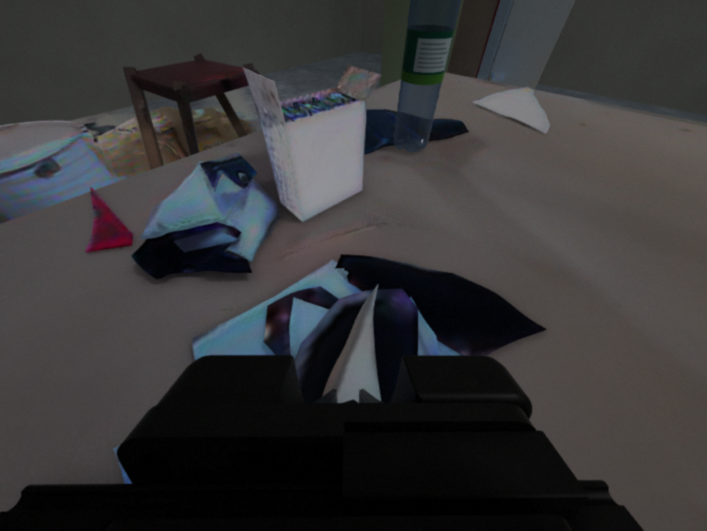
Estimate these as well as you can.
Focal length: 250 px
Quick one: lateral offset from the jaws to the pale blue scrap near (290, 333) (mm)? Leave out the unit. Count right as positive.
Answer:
-47
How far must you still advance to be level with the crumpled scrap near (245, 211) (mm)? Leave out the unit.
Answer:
209
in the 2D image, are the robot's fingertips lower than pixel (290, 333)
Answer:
yes
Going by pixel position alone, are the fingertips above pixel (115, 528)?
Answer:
yes
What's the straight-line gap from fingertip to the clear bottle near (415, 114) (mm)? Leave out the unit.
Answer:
422
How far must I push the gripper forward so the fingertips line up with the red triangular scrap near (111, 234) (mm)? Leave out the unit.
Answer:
196
